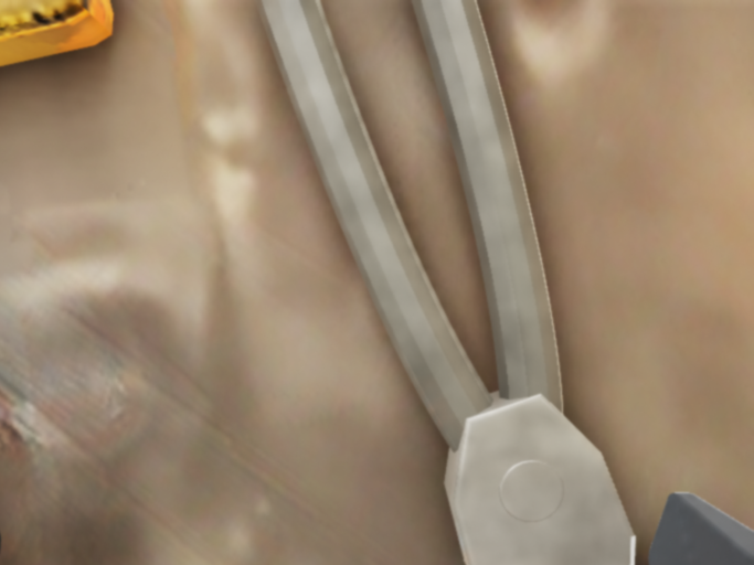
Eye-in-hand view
jaw alignment to the spot at (27, 22):
left 4.2 cm; up 6.3 cm
the grey steel pliers at (530, 494) left-right relation to gripper:
right
the spot at (362, 161) separation from fingertips:
5.3 cm
the spot at (85, 13) vertical displacement from gripper boresight, wrist camera:
up 6.4 cm
forward gap from the gripper tips along the gripper's axis to the grey steel pliers at (530, 494):
0.5 cm
sideways alignment to the spot at (85, 13):
left 3.5 cm
